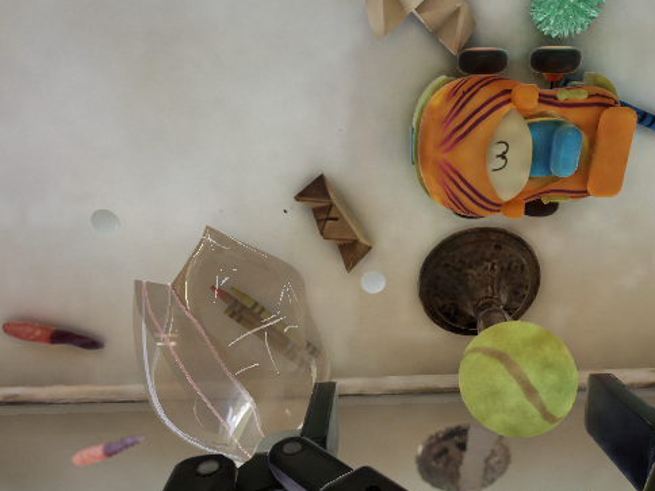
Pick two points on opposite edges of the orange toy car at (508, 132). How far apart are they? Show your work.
Actual span ≈ 12.1 cm
Edges: (410, 132), (633, 132)
Apparent span = 633 − 410 = 223 px
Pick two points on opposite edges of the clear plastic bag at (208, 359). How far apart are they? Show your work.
Actual span ≈ 12.7 cm
Edges: (151, 404), (304, 285)
Apparent span = √((304 − 151)² + (404 − 285)²) = 194 px
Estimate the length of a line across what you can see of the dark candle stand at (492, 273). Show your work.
Actual span ≈ 9.4 cm
Edges: (419, 300), (537, 257)
Apparent span = √((537 − 419)² + (300 − 257)²) = 126 px
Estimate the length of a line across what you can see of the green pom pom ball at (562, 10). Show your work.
Actual span ≈ 3.6 cm
Edges: (530, 10), (600, 10)
Apparent span = 600 − 530 = 70 px
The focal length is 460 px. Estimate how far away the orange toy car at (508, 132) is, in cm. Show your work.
Depth = focal length × actual span ÷ apparent span = 460 × 12.1 ÷ 223 = 25.0 cm
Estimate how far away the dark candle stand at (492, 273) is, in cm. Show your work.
Depth = focal length × actual span ÷ apparent span = 460 × 9.4 ÷ 126 = 34.3 cm
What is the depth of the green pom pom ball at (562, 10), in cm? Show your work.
Depth = focal length × actual span ÷ apparent span = 460 × 3.6 ÷ 70 = 23.7 cm
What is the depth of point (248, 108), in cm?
29.4
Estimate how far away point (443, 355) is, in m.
0.396
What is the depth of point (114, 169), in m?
0.312
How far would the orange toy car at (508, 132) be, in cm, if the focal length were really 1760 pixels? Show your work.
Depth = focal length × actual span ÷ apparent span = 1760 × 12.1 ÷ 223 = 95.5 cm
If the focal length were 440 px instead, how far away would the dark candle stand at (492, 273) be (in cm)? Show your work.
Depth = focal length × actual span ÷ apparent span = 440 × 9.4 ÷ 126 = 32.8 cm
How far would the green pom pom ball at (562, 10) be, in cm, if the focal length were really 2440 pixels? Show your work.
Depth = focal length × actual span ÷ apparent span = 2440 × 3.6 ÷ 70 = 125.5 cm
